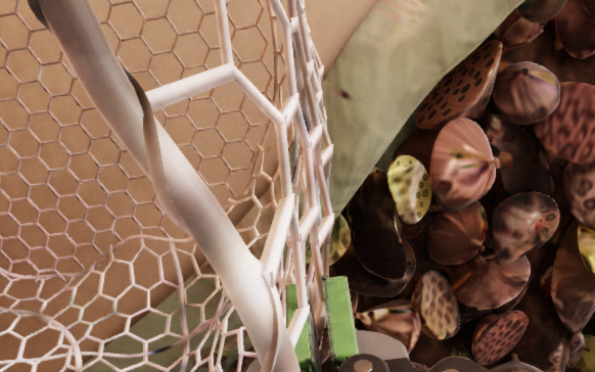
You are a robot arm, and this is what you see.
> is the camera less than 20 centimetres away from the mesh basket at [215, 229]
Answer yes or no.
yes
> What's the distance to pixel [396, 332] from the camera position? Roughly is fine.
69 centimetres
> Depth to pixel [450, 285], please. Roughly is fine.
80 centimetres
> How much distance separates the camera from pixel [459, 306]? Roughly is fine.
76 centimetres
